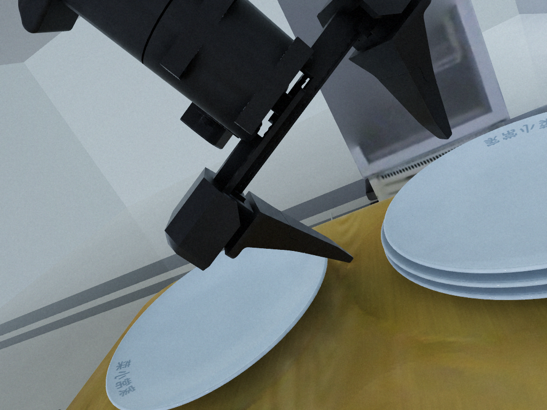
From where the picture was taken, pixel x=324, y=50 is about 0.201m away.
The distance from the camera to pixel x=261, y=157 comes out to 0.209m.
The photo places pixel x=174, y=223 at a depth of 0.190m.
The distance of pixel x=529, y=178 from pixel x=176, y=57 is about 0.264m.
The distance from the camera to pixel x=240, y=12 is 0.175m.
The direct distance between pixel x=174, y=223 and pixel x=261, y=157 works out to 0.058m.
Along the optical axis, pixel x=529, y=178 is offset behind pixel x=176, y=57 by 0.116m.
